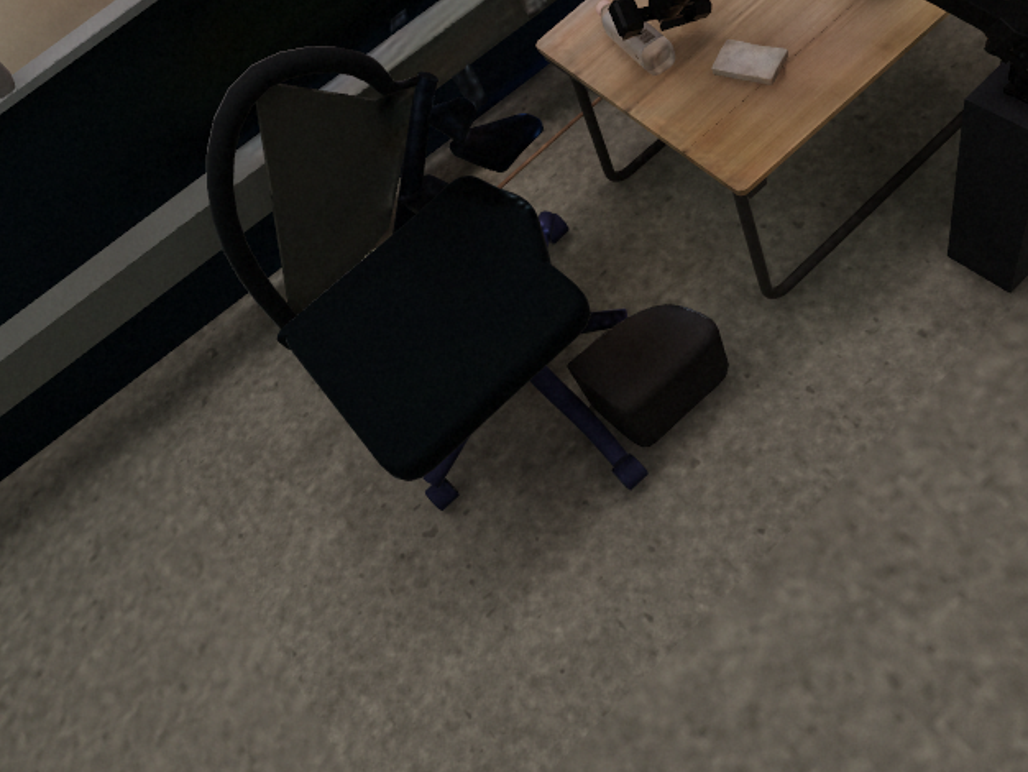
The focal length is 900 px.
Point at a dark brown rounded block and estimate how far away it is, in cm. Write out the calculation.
Pixel: (631, 373)
Endpoints: (600, 413), (705, 317)
Size in the image = sqrt((705 - 600)^2 + (413 - 317)^2) = 142 px
True size ≈ 28.5 cm
Distance from the camera = focal length * true size / size in the image = 900 * 28.5 / 142 = 180.6 cm
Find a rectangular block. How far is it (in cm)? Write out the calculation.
Pixel: (762, 69)
Endpoints: (717, 55), (781, 67)
Size in the image = sqrt((781 - 717)^2 + (67 - 55)^2) = 65 px
True size ≈ 11.8 cm
Distance from the camera = focal length * true size / size in the image = 900 * 11.8 / 65 = 163.4 cm
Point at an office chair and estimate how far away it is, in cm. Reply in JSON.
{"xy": [463, 252], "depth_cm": 159.6}
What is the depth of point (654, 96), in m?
1.61
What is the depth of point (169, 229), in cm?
186.6
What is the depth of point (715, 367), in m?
1.72
